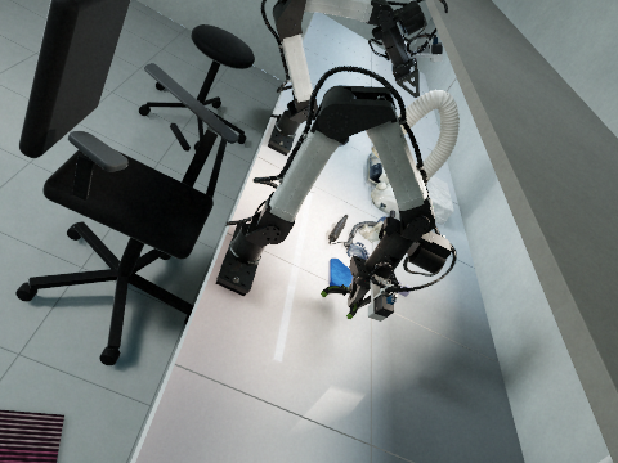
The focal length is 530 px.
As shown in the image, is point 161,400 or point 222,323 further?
point 222,323

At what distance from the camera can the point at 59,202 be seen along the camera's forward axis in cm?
143.2

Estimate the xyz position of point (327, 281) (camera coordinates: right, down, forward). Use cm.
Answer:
(4.3, 11.4, 121.2)

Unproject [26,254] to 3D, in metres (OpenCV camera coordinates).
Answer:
(-0.946, 0.075, 1.779)

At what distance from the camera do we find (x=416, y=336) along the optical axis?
1223mm

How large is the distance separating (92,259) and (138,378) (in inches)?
19.81

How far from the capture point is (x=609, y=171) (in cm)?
92.9

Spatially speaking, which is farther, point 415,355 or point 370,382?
point 415,355

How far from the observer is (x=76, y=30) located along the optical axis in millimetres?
1180

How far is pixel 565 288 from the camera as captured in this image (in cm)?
46.5

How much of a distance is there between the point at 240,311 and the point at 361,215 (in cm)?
61.1

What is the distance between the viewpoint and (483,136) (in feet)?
2.514

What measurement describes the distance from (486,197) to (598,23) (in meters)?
0.617

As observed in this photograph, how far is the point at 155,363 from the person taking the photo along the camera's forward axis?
1.712 m

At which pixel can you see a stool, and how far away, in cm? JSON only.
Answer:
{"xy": [237, 57], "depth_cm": 260.2}

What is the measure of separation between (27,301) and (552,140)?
1537 millimetres

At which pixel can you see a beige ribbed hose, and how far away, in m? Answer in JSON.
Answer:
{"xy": [417, 113], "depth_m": 1.553}

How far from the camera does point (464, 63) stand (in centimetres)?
100.4

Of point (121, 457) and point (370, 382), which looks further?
point (121, 457)
